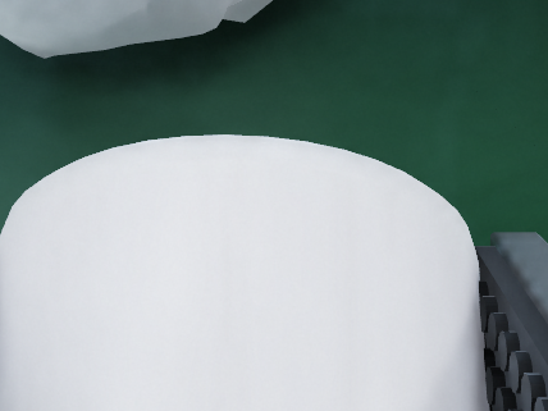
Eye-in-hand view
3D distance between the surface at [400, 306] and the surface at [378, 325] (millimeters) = 3
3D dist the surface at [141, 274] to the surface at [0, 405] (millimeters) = 15
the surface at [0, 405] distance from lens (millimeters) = 84
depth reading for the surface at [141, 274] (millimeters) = 81
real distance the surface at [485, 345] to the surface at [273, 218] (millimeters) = 27
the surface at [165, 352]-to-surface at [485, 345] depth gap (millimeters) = 20
